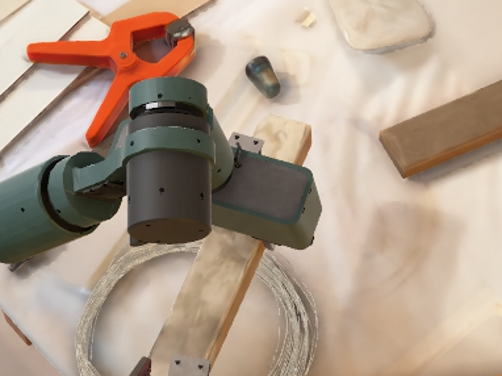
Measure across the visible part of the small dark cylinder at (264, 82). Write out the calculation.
Real size ≈ 4.1 cm
Edges: (253, 59), (272, 98)
Apparent size = sqrt((272 - 253)^2 + (98 - 59)^2) = 43 px
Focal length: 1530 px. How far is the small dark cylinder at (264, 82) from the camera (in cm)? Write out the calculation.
Depth = focal length * real size / apparent size = 1530 * 4.1 / 43 = 145.9 cm
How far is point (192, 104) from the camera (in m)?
0.98
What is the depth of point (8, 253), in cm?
109.3
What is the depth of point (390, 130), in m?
1.41
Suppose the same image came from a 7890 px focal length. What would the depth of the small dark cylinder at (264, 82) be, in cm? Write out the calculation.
Depth = focal length * real size / apparent size = 7890 * 4.1 / 43 = 752.3 cm
